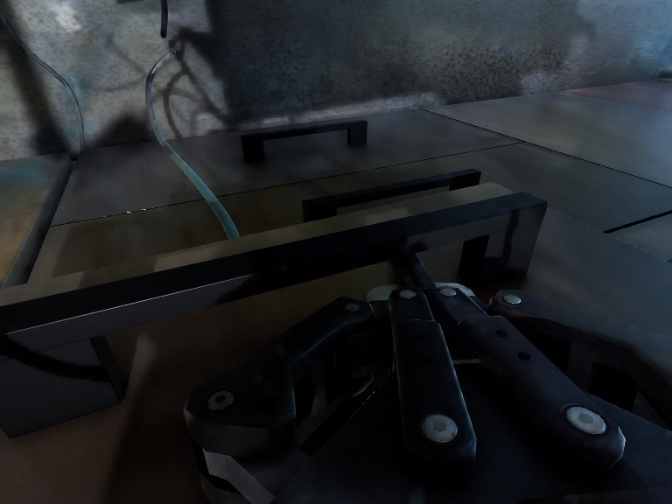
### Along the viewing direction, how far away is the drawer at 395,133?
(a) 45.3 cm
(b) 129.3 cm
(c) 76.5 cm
c

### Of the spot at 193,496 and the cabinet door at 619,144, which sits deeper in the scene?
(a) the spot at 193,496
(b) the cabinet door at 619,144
b

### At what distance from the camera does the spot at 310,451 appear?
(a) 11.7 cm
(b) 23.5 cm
a

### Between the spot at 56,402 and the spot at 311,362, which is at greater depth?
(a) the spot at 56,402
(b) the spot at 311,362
a

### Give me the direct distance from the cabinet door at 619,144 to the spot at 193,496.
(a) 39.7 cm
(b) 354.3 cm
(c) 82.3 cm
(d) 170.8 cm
c

